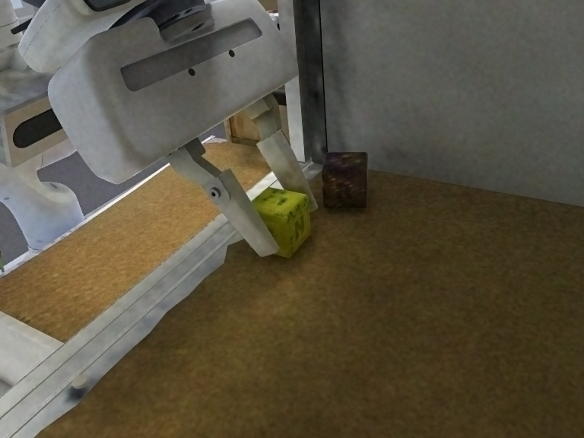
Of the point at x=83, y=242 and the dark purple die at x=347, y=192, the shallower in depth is the dark purple die at x=347, y=192.
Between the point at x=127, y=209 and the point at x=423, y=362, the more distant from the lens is the point at x=127, y=209.
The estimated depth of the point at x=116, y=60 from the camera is 0.285 meters.
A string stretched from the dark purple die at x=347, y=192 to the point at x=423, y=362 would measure 0.169 meters.
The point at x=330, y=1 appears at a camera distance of 0.420 meters.
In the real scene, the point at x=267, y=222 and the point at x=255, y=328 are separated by 0.081 meters, point to point.
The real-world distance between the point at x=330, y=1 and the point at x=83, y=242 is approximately 0.625 meters.
